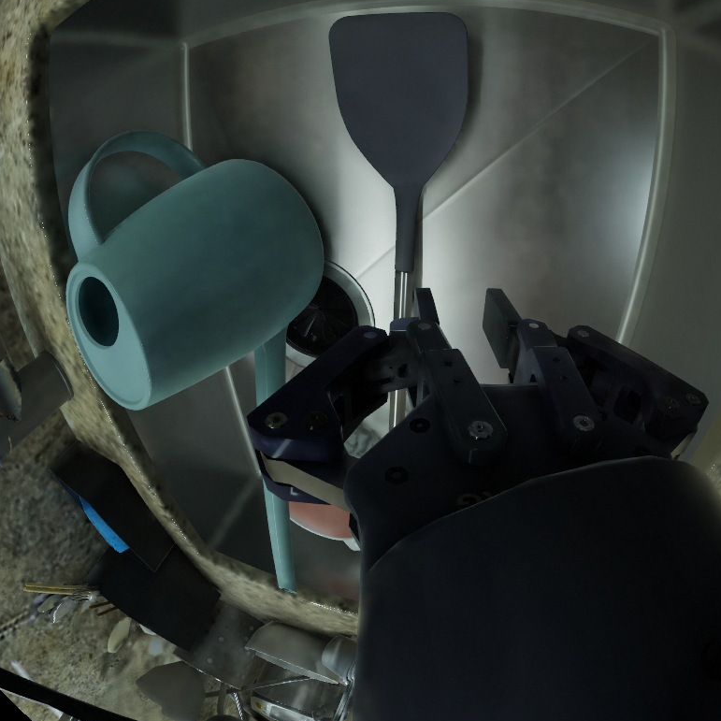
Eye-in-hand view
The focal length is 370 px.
camera depth of the gray utensil at column 400, row 78	18.0 centimeters
measured depth of the dark gray ladle at column 223, row 686	38.4 centimeters
the black sink caddy at column 180, row 588 observed depth	38.4 centimeters
depth difference (the kitchen utensil at column 183, row 677 farther than point column 647, row 220)	17.1 centimeters
the teal watering can at column 142, row 295 distance to camera	15.5 centimeters
